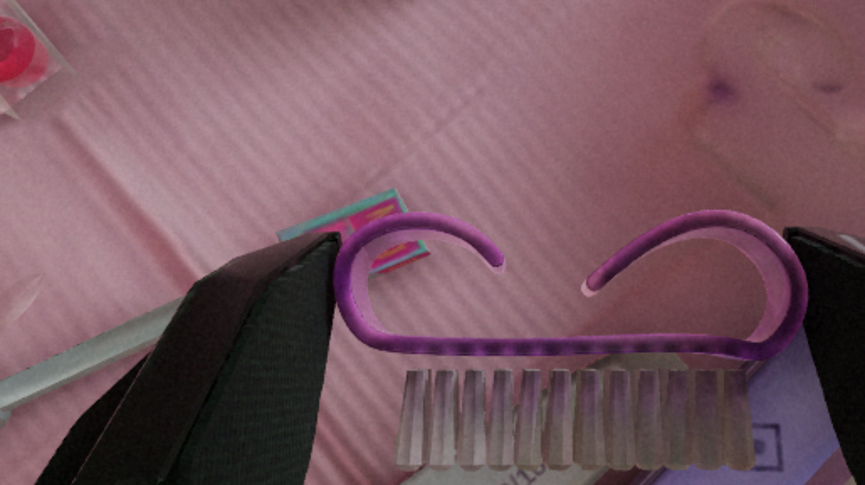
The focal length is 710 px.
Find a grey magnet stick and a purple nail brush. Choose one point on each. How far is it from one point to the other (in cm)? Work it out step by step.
Grey magnet stick: at (86, 361), depth ≈ 13.9 cm
Purple nail brush: at (697, 418), depth ≈ 9.1 cm
Difference across the image ≈ 10.8 cm
Depth difference = 13.9 − 9.1 = 4.8 cm
Total distance = √(difference across the image² + depth difference²) = √(10.8² + 4.8²) = 11.8 cm
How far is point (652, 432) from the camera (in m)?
0.090
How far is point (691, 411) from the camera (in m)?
0.095
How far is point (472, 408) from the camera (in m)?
0.091
